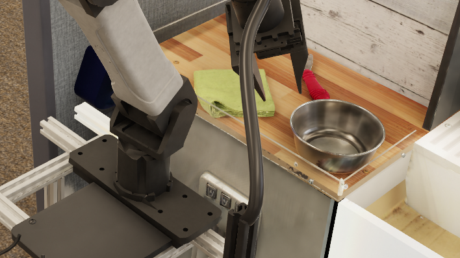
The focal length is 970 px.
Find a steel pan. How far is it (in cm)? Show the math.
Location: (347, 149)
Opposite edges: (294, 109), (372, 156)
Apparent size = sqrt((372 - 294)^2 + (156 - 109)^2) = 91 px
Real size ≈ 11.6 cm
Distance from the camera = focal length * real size / apparent size = 970 * 11.6 / 91 = 123.6 cm
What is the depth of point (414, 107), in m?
1.34
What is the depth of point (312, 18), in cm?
144.5
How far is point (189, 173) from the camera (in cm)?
141.2
